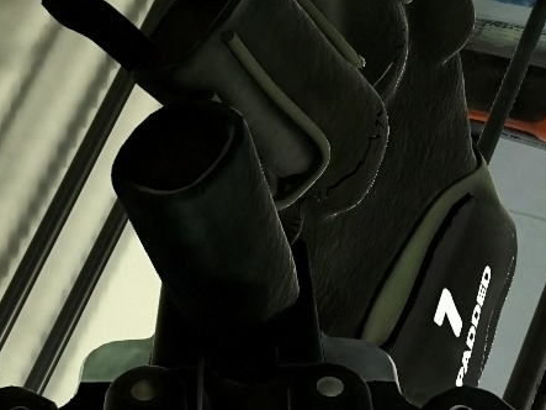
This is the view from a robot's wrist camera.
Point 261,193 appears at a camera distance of 137 mm.
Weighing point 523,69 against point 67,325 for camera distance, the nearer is point 67,325.
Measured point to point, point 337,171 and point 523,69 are 350 mm apart.
